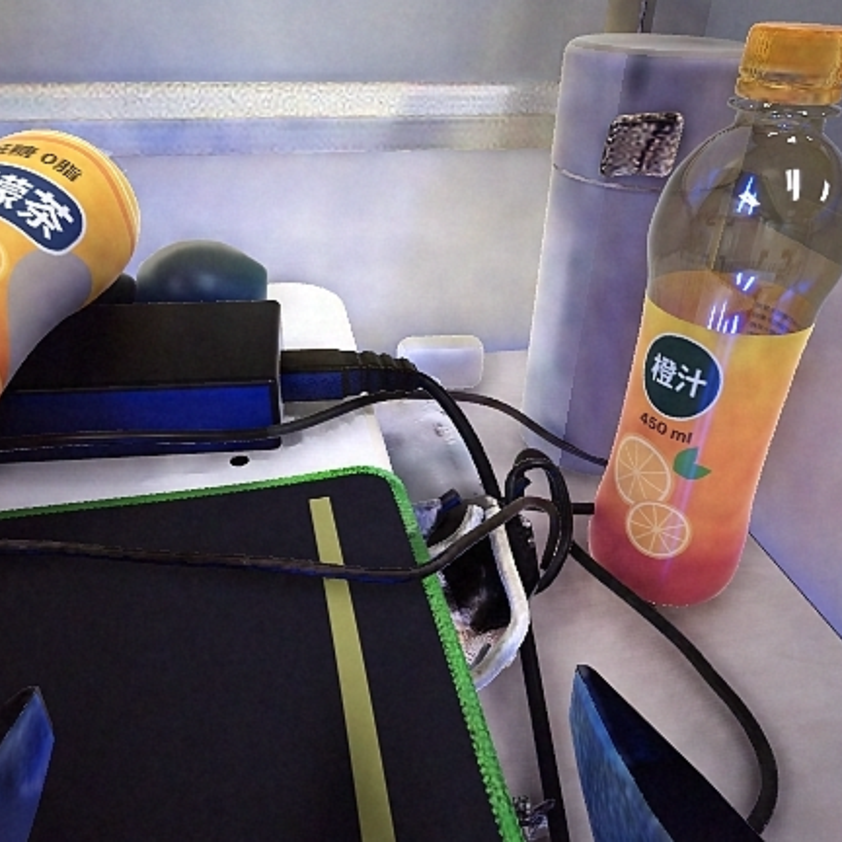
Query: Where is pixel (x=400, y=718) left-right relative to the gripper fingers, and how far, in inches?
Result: right by 0.6 in
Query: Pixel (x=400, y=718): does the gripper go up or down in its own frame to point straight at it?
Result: down
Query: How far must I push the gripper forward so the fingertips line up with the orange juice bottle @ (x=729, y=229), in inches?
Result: 5.9 in
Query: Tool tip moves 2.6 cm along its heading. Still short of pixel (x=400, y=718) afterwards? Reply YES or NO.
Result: YES
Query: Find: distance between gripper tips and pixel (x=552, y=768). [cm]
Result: 15.6 cm
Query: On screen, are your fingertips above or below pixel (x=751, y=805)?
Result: above
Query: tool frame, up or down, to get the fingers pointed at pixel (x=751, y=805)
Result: down
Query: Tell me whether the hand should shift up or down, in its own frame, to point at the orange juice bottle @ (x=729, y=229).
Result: up
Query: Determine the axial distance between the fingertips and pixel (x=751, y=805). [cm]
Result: 7.7 cm
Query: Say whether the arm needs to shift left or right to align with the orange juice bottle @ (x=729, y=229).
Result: right
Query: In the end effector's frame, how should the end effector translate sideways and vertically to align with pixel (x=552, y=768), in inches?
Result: right by 2.5 in, down by 4.7 in
